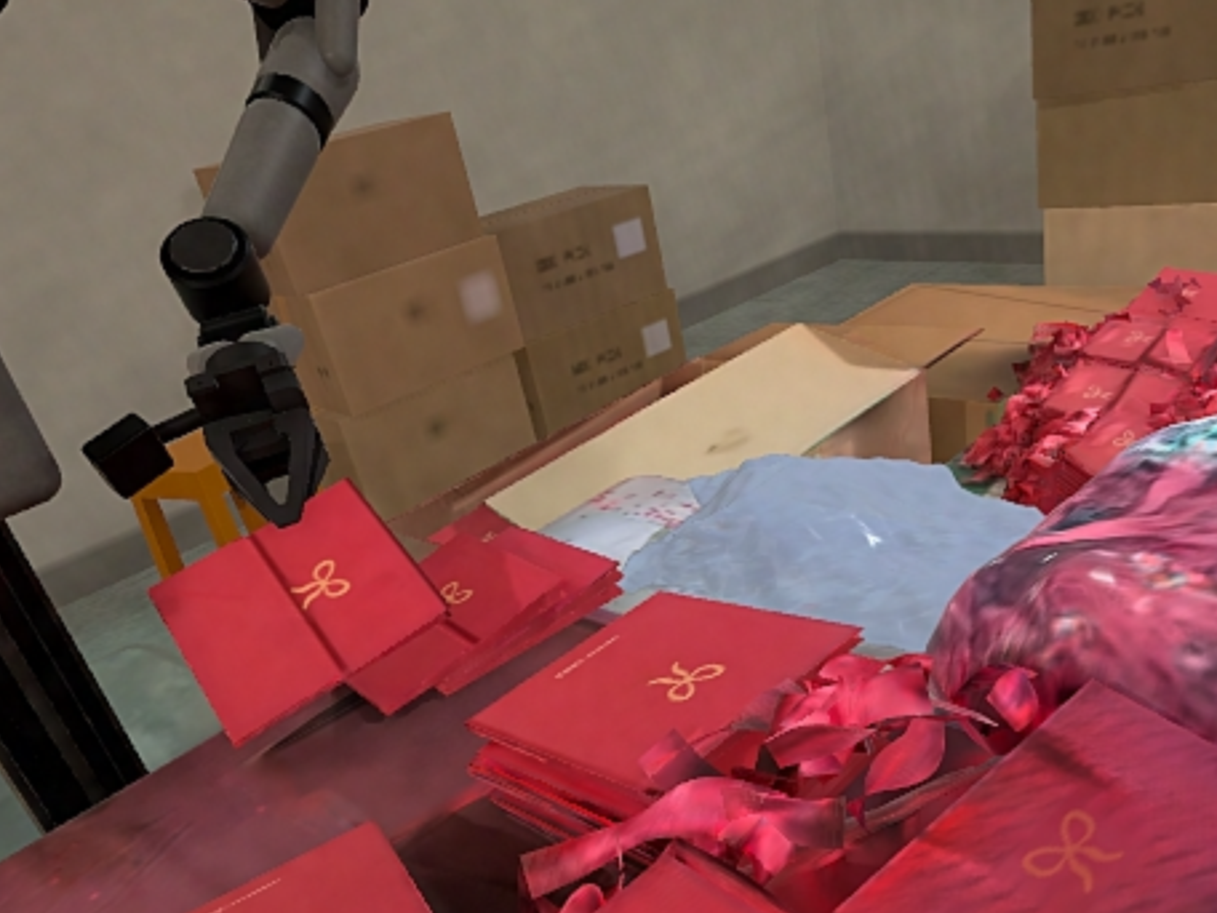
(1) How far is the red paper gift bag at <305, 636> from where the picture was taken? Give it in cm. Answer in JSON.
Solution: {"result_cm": 59}
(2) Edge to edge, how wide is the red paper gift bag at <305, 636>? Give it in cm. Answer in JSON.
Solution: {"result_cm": 14}
